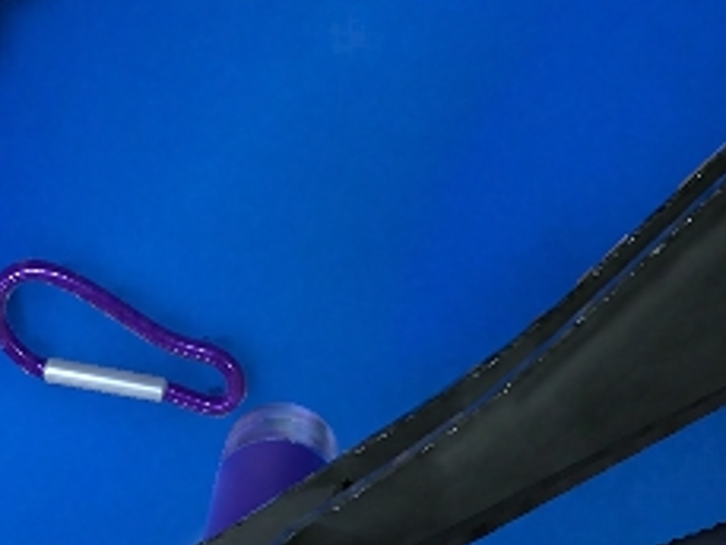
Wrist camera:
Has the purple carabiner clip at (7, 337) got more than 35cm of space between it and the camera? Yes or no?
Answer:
no
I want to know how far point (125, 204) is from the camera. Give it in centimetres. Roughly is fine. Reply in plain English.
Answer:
Roughly 22cm from the viewpoint.
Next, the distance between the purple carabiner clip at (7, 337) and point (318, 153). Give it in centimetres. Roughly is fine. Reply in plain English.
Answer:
Best guess: 6cm.
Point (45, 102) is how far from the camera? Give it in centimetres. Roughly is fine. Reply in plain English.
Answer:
Close to 21cm.
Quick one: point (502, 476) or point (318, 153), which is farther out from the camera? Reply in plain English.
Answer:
Point (318, 153) is the more distant one.
